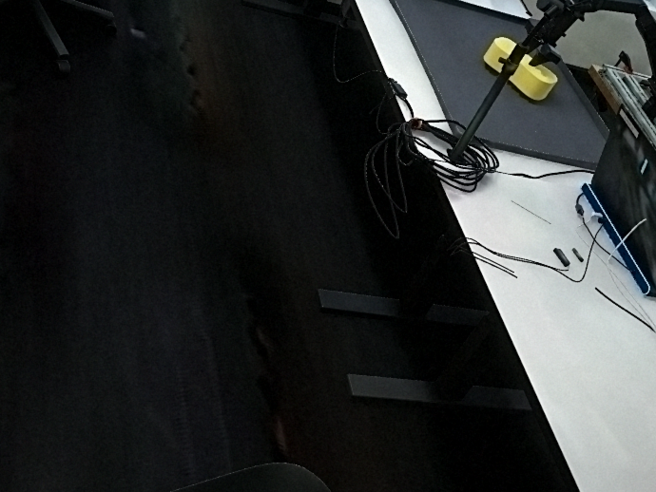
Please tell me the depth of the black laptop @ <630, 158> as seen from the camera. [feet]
7.7 ft.

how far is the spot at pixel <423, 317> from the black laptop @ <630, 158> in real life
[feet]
3.2 ft.

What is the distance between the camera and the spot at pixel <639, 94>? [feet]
10.4 ft.

